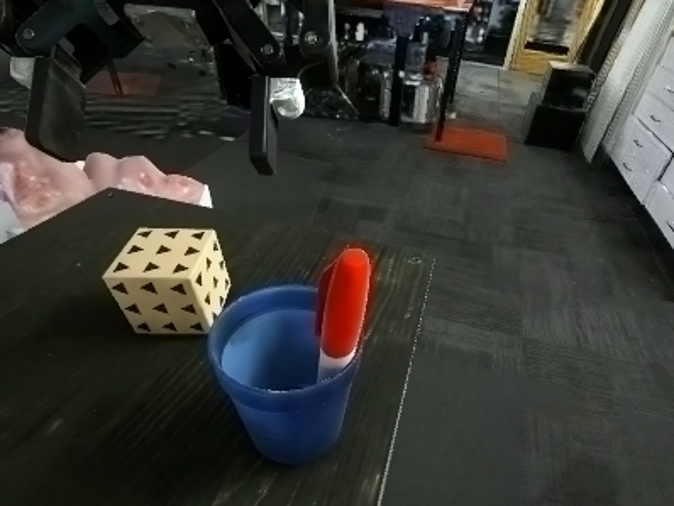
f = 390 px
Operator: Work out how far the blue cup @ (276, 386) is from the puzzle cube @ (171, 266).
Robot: About 4.2 inches
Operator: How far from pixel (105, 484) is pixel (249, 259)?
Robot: About 8.5 inches
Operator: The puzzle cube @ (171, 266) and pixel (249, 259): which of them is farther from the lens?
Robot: Pixel (249, 259)
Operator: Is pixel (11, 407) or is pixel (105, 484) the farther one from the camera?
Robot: Pixel (11, 407)
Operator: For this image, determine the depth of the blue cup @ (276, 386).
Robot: About 10.0 inches
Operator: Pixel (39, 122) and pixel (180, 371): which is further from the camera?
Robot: Pixel (180, 371)
